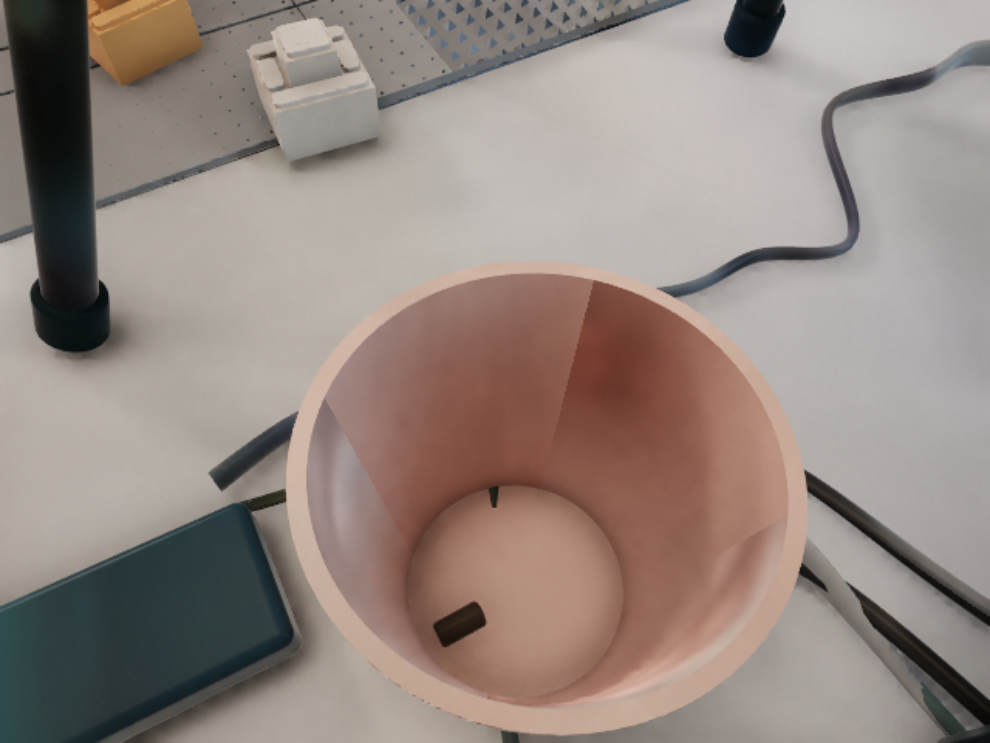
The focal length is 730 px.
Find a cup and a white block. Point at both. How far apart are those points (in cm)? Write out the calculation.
Cup: pixel (656, 508), depth ≈ 14.9 cm
White block: pixel (305, 65), depth ≈ 21.7 cm
Gap across the image ≈ 14.9 cm
Depth gap = 21.7 - 14.9 = 6.8 cm
Total distance = sqrt(gap across the image^2 + depth gap^2) = sqrt(14.9^2 + 6.8^2) = 16.4 cm
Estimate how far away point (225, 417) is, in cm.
19.1
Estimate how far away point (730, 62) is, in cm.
27.2
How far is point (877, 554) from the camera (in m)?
0.18
